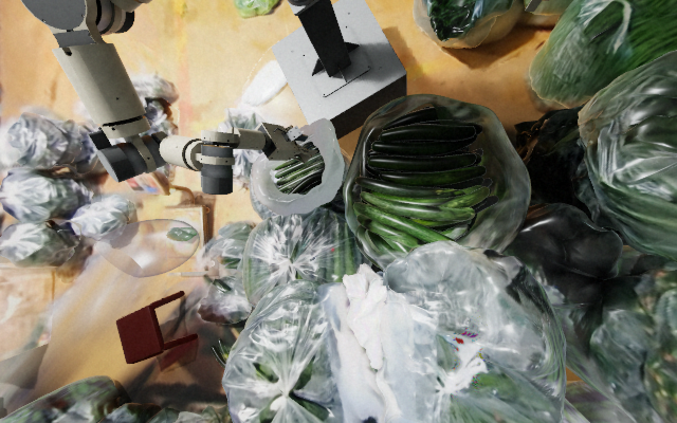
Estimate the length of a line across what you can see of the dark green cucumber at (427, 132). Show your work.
True size ≈ 24.2 cm
Opposite edges: (380, 132), (475, 132)
Apparent size = 475 - 380 = 95 px
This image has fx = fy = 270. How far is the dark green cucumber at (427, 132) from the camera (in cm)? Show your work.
Depth = focal length * true size / apparent size = 270 * 24.2 / 95 = 68.8 cm
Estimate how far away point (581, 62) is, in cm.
101.5
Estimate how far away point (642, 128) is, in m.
0.583
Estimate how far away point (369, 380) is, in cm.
72.6
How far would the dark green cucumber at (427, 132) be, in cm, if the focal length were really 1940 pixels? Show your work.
Depth = focal length * true size / apparent size = 1940 * 24.2 / 95 = 494.2 cm
